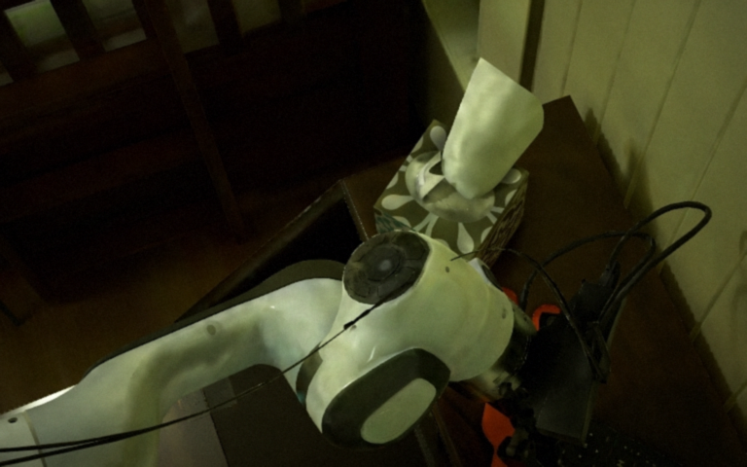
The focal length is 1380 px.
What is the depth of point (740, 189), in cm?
119.4
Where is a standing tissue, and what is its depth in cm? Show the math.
Pixel: (485, 124)
Edges: (448, 181), (518, 83)
Apparent size = √((518 - 448)² + (181 - 83)²) = 120 px
True size ≈ 11.6 cm
Distance = focal length · true size / apparent size = 1380 · 11.6 / 120 = 133.4 cm
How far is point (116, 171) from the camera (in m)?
2.199
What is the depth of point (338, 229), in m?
1.575
